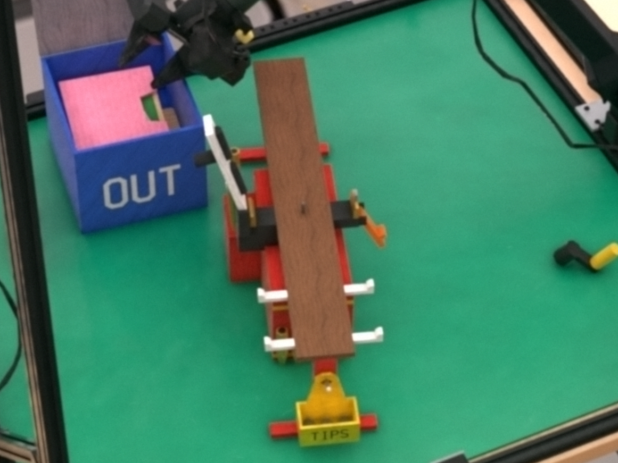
How far back from the lens is the crank near [596, 262]? 2.52m.
How far back from the lens is the yellow tip box near [328, 402]? 2.32m.
How far back from the lens is pixel [205, 23]? 2.45m.
How far back from the lens is pixel [530, 12]? 2.87m.
How far back from the lens is pixel [174, 117]? 2.63m.
